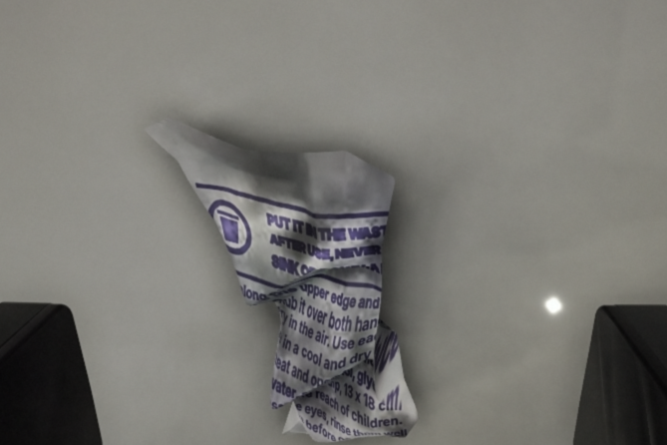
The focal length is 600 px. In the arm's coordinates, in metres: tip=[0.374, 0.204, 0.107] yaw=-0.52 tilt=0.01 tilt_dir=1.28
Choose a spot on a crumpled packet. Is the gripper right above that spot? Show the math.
Crumpled packet: at (330, 275)
Where the gripper would land: (344, 319)
Error right in the image ≈ -0.002 m
Error up in the image ≈ 0.005 m
Image right, in the arm's axes = (cos(yaw), sin(yaw)) = (cos(-0.52), sin(-0.52)) = (0.868, -0.497)
Image up, in the arm's axes = (-sin(yaw), cos(yaw)) = (0.497, 0.868)
Move = error right × image right + error up × image up = -0.002 × (0.868, -0.497) + 0.005 × (0.497, 0.868) = (0.001, 0.005) m
Target = tip + move = (0.374, 0.204) + (0.001, 0.005) = (0.375, 0.209) m
Distance to move = √(0.001² + 0.005²) = 0.005 m
Lined up (within 0.02 m)? 0.005 < 0.02, so yes
